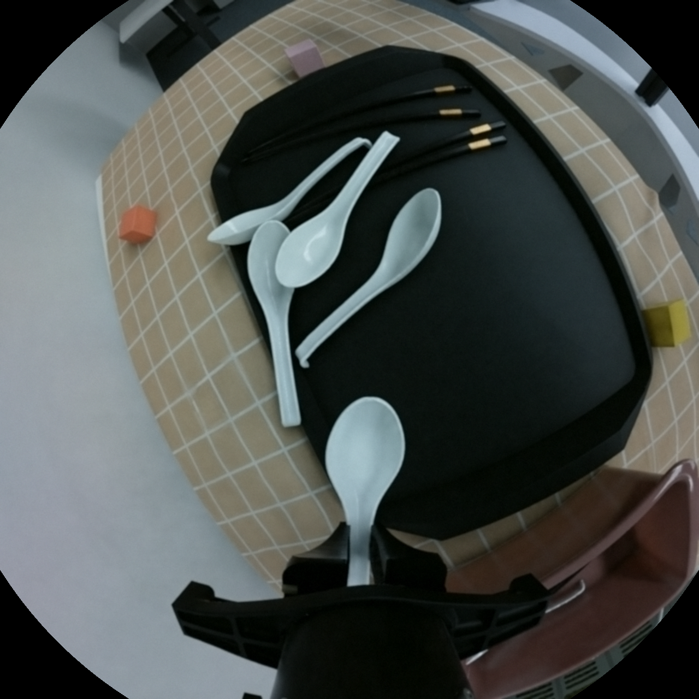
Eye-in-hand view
- If the gripper moves 30 millimetres in the direction it points, is it still short of the orange cube seen at (137, 218), or not? Return JSON.
- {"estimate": true}
- how much do we shift the wrist sideways to center the fingers on the orange cube seen at (137, 218)
Answer in mm. Return JSON. Count right as positive.
- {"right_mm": -250}
